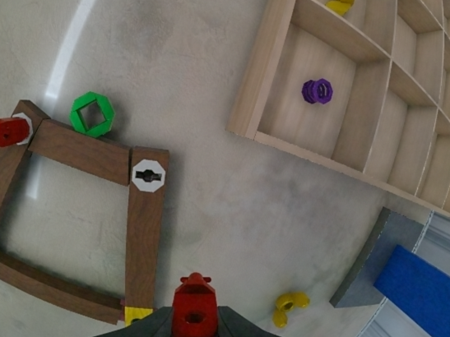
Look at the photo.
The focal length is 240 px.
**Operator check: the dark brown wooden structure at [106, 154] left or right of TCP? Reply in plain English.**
My answer: left.

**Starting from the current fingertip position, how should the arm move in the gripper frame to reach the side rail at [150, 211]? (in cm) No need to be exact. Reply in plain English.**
3 centimeters left, 3 centimeters up and 10 centimeters forward in the hand's frame.

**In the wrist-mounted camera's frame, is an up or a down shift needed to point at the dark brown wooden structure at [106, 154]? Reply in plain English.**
That's a move up.

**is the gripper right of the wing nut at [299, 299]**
no

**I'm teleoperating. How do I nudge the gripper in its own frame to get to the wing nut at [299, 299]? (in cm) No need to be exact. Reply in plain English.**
Using the gripper's own axes, the move from the fingertips to the wing nut at [299, 299] is 11 centimeters right, 9 centimeters down and 15 centimeters forward.

